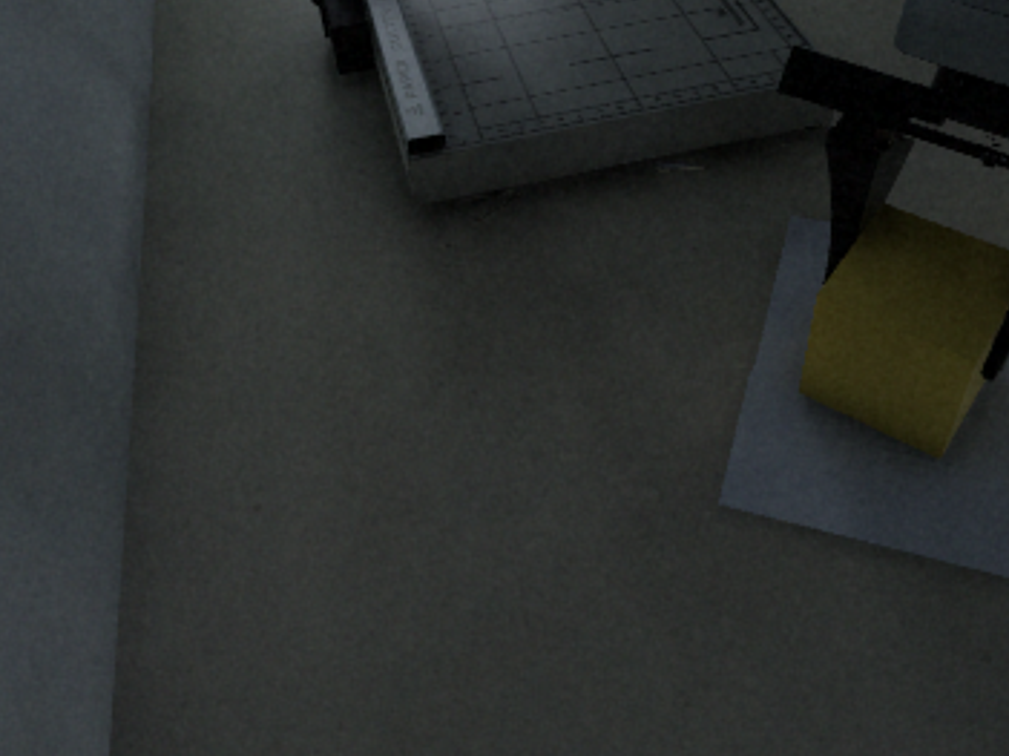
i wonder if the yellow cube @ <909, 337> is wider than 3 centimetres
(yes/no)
Yes
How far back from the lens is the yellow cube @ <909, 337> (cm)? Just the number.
37.1
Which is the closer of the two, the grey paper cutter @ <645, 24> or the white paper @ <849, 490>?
white paper
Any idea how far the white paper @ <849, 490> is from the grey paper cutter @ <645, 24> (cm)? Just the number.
29.0
